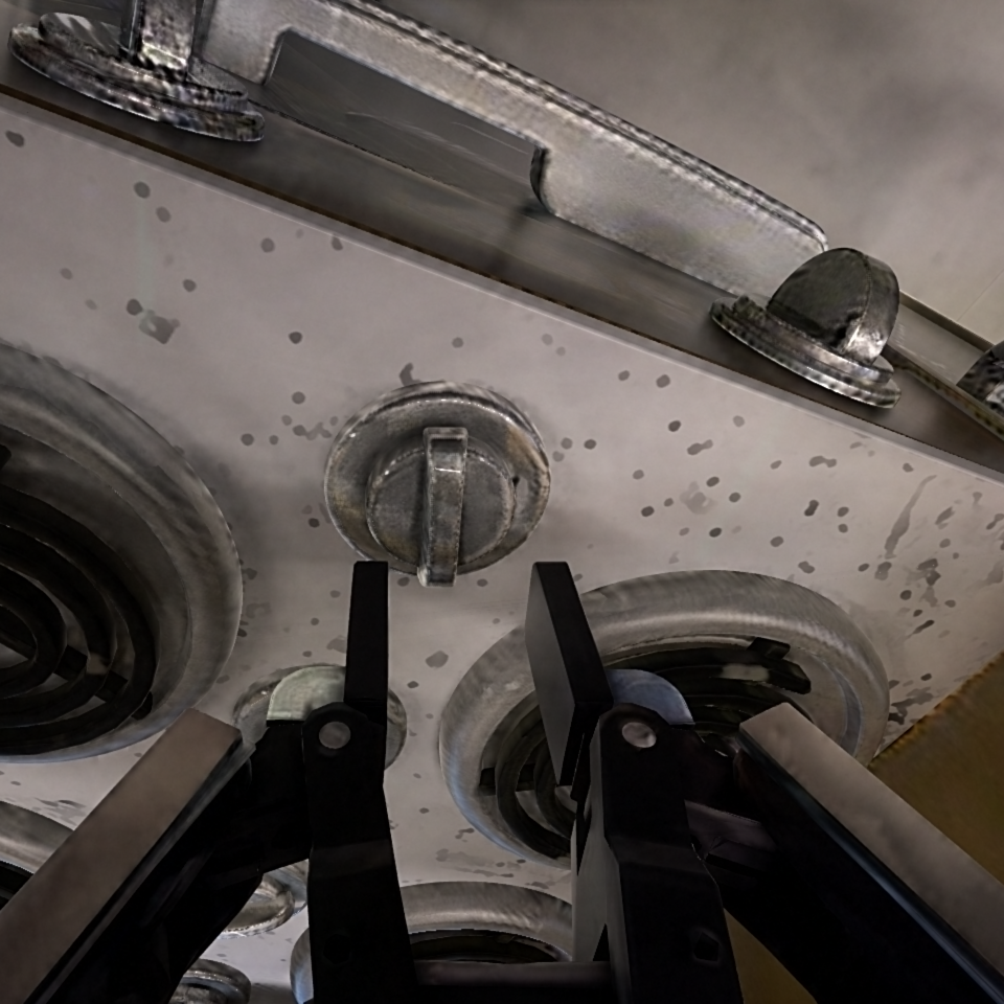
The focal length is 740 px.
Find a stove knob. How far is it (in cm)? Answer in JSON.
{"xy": [447, 484], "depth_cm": 15.5}
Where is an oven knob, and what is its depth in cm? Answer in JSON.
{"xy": [138, 45], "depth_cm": 15.1}
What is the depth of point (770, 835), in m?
0.10
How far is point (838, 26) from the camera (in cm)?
60.2
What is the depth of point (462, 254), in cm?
16.5
